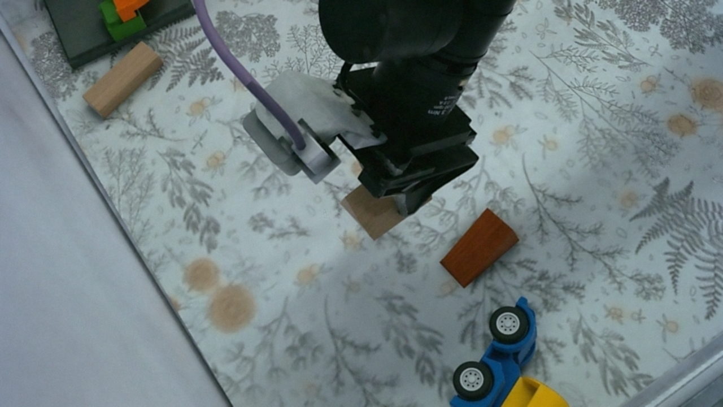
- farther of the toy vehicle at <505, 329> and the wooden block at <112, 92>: the wooden block
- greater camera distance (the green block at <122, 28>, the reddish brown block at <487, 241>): the green block
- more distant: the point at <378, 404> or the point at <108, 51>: the point at <108, 51>
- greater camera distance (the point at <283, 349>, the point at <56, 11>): the point at <56, 11>
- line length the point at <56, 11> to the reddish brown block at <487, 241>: 18.5 inches
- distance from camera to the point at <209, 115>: 33.0 inches
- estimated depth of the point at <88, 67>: 34.5 inches
